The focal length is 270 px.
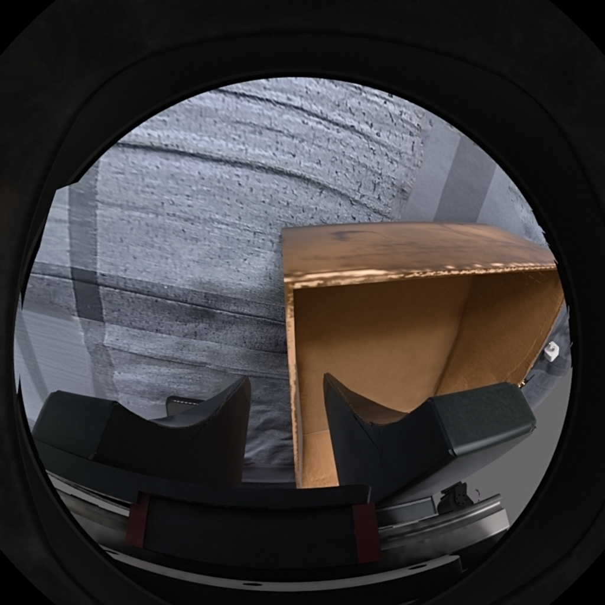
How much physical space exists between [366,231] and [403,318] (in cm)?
12.5

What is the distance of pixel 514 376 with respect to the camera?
0.195 meters

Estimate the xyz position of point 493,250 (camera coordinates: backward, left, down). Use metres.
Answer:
(-0.138, -0.120, -0.033)

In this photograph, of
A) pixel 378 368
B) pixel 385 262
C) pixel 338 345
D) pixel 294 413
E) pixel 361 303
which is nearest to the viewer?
pixel 385 262

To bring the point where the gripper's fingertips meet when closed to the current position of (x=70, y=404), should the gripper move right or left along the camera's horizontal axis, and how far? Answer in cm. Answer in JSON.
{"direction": "left", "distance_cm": 3.2}

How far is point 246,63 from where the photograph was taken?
0.46 inches

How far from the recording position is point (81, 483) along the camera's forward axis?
0.022 metres

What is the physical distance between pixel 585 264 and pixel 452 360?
35.3 centimetres

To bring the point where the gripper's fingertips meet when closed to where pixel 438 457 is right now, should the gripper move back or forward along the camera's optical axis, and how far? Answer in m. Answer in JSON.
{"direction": "back", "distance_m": 0.111}

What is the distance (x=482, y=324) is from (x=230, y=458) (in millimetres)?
272

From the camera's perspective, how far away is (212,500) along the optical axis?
2.4cm

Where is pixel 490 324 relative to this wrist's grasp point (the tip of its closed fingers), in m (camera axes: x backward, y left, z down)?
(-0.091, -0.205, -0.015)

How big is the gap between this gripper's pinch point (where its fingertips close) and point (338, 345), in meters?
0.131

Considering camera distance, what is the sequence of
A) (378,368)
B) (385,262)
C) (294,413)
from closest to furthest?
(385,262), (294,413), (378,368)

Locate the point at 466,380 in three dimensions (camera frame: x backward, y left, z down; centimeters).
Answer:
(-27.5, -19.8, 9.4)

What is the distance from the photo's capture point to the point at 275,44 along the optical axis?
0.040 ft

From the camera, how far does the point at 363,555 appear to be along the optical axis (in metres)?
0.020

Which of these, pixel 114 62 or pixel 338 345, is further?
pixel 338 345

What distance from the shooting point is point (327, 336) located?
25.7 centimetres

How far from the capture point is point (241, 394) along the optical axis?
12.2cm

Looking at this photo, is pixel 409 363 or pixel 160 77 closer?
pixel 160 77

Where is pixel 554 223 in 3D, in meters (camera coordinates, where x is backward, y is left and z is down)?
(-0.010, -0.015, -0.005)

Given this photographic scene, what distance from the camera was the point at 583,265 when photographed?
0.010 metres

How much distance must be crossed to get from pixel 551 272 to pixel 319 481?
0.335m

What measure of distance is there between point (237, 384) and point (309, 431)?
0.866 ft

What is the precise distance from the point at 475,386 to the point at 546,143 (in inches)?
12.74
